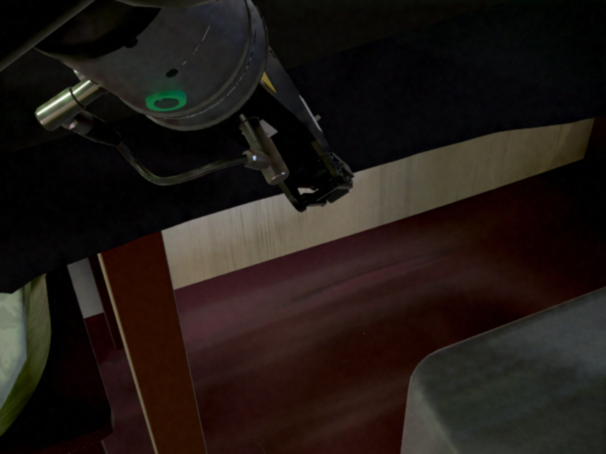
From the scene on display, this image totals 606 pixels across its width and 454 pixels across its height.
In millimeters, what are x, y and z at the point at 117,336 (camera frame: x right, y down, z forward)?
(-278, 164, 1314)

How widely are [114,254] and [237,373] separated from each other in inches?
28.57

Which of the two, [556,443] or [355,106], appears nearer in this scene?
[355,106]

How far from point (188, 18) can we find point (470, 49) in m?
0.310

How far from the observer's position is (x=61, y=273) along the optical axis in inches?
39.73

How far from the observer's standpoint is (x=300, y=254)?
1.460 m

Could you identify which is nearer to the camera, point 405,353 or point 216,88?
point 216,88

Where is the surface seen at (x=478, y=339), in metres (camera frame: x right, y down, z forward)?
(0.204, 0.130, 1.020)

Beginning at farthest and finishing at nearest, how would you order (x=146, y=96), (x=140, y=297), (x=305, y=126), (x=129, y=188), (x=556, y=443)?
1. (x=556, y=443)
2. (x=140, y=297)
3. (x=129, y=188)
4. (x=305, y=126)
5. (x=146, y=96)

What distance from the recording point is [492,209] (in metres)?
1.522

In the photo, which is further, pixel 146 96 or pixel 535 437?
pixel 535 437

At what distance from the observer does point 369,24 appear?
0.533m

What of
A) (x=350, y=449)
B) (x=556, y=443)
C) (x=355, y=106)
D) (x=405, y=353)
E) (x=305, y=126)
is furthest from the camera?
(x=405, y=353)

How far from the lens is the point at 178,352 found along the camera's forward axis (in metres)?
0.705

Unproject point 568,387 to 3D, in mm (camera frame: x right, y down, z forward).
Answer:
(293, 177, 971)

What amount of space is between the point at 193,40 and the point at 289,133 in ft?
0.348

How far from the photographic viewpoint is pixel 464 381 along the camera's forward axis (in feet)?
3.211

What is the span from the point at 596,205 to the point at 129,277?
1.101 m

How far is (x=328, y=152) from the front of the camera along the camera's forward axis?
39.2cm

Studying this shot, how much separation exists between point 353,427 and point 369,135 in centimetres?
78.9

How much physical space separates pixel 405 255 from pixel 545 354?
18.65 inches

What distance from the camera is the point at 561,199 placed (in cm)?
153.5

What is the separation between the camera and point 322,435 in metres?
1.227
